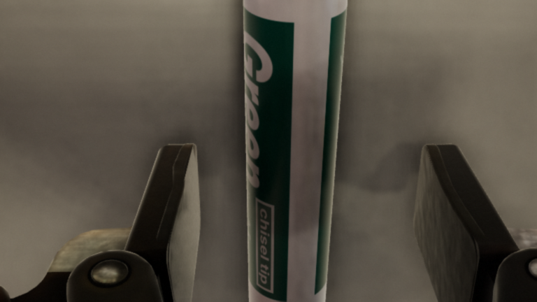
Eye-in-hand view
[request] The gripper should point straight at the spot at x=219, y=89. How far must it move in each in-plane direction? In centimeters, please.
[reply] 2 centimetres left, 2 centimetres up.
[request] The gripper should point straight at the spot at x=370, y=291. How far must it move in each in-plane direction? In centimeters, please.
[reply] 2 centimetres right, 4 centimetres down.
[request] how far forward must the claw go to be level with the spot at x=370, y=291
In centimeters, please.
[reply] 1 centimetre.
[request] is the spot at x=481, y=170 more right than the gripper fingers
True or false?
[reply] True.
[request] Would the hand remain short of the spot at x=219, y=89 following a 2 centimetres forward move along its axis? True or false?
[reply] False.
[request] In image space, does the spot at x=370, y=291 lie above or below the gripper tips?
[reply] The spot at x=370, y=291 appears below the gripper tips in the image.
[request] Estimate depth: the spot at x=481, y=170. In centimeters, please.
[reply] 14 centimetres.
